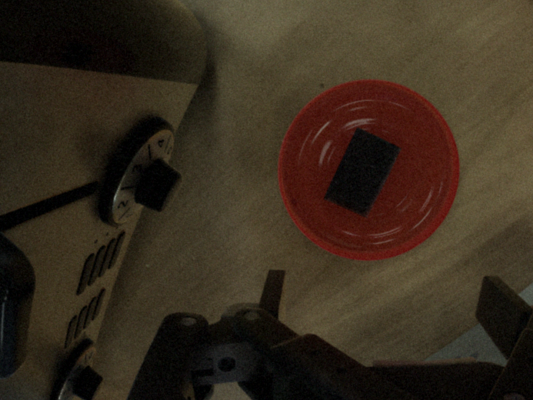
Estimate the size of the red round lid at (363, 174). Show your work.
Physical size ≈ 9.0 cm
Endpoints: (304, 234), (433, 105)
Size in pixels = √((433 − 304)² + (234 − 105)²) = 182 px
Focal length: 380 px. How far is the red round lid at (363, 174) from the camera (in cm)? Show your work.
Depth = focal length × physical size / size in pixels = 380 × 9.0 / 182 = 18.8 cm
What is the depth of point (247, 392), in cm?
10.6
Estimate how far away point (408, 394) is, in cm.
7.1
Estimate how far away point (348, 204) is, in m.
0.19
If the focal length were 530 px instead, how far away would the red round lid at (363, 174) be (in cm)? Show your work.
Depth = focal length × physical size / size in pixels = 530 × 9.0 / 182 = 26.2 cm
